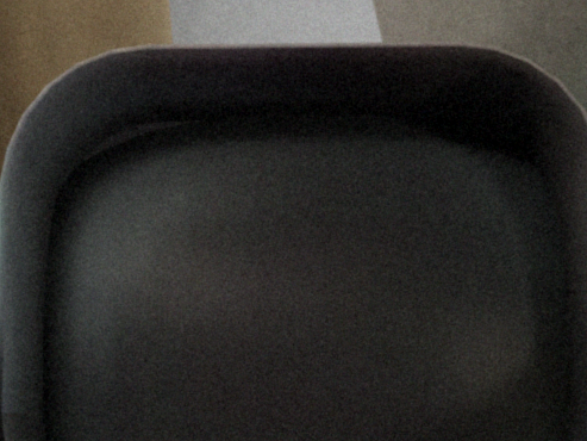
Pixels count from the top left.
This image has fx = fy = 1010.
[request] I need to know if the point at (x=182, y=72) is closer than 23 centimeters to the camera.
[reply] yes
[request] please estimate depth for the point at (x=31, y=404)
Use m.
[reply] Depth: 0.124 meters.
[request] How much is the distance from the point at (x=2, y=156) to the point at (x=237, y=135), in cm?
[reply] About 71.0 centimeters, straight-line.
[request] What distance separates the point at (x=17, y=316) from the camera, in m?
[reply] Estimated at 0.119 meters.
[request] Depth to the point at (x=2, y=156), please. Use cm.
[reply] The camera is 81.3 centimeters from the point at (x=2, y=156).
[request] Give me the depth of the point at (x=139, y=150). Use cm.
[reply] 14.3 centimeters, roughly.
